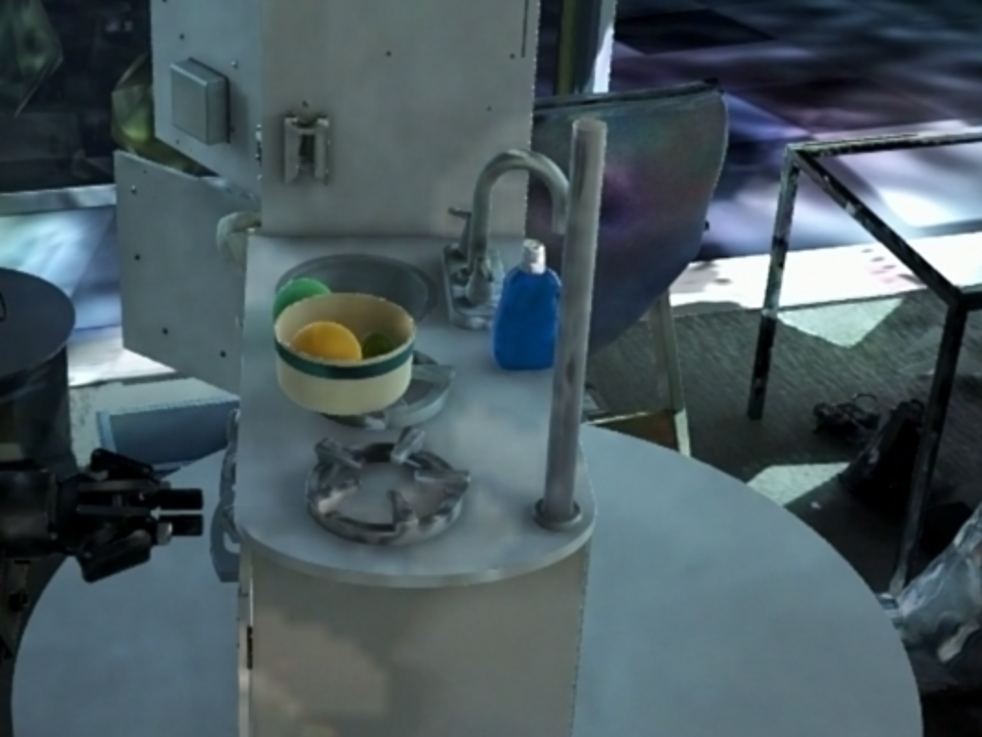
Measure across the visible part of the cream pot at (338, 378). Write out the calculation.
True size ≈ 11.8 cm
Edge pixels: (276, 353), (412, 353)
Size in the image = 412 - 276 = 136 px
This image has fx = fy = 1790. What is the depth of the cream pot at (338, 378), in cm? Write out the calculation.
Distance from the camera = focal length · true size / size in the image = 1790 · 11.8 / 136 = 155.3 cm
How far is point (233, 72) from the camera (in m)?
2.16
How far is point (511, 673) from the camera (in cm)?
158.3
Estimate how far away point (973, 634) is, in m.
3.12
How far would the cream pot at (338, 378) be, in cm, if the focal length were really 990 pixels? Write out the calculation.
Distance from the camera = focal length · true size / size in the image = 990 · 11.8 / 136 = 85.9 cm
